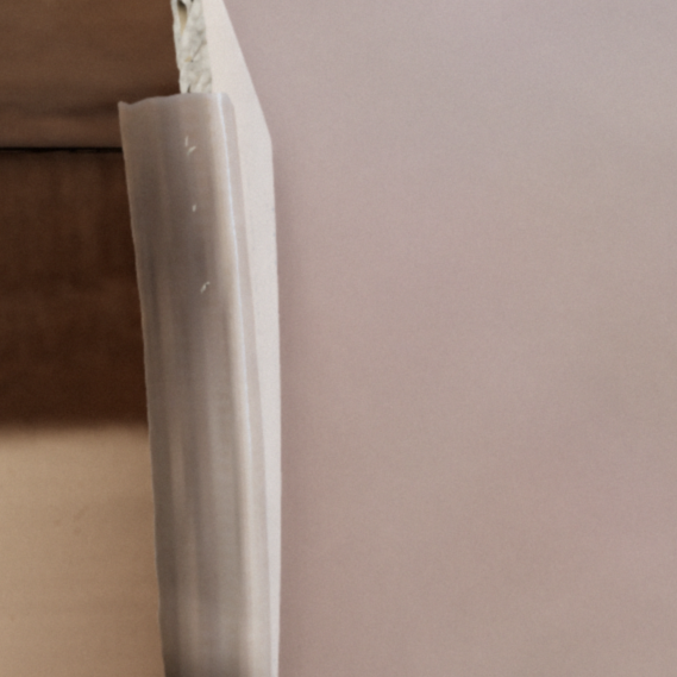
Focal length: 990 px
Operator: Distance of the spot at pixel [204, 323] from the lens?
Robot: 12.4 cm
Operator: i need the depth for the spot at pixel [582, 49]
Robot: 31.6 cm
Operator: From the viewpoint of this shot, is the spot at pixel [95, 566] under 17 cm away? Write 1 for yes and 0 for no.
Robot: 0
Operator: camera to the spot at pixel [631, 35] distance pls
Robot: 31.6 cm
Operator: Is the spot at pixel [399, 73] nearer to the camera than the spot at pixel [218, 670], or the other way round?
Robot: The spot at pixel [218, 670]
